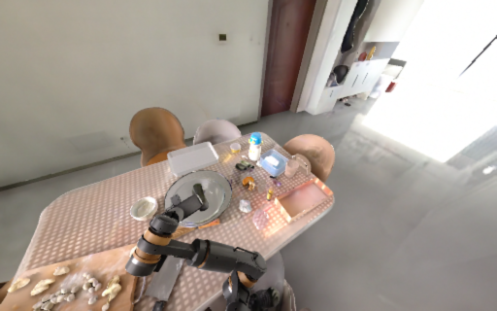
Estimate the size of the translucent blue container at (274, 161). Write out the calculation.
Physical size ≈ 18.2 cm
Edges: (263, 153), (284, 170)
Apparent size = sqrt((284 - 263)^2 + (170 - 153)^2) = 27 px
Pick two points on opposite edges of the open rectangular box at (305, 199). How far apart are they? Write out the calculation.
Physical size ≈ 14.6 cm
Edges: (297, 186), (311, 209)
Apparent size = sqrt((311 - 297)^2 + (209 - 186)^2) = 27 px
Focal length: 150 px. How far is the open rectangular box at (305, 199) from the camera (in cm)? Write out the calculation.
Depth = focal length * physical size / apparent size = 150 * 14.6 / 27 = 81.1 cm
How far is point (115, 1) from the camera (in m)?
1.21
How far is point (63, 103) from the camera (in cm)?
141.6
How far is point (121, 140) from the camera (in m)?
1.86
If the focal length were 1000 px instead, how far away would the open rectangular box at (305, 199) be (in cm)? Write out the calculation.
Depth = focal length * physical size / apparent size = 1000 * 14.6 / 27 = 540.7 cm
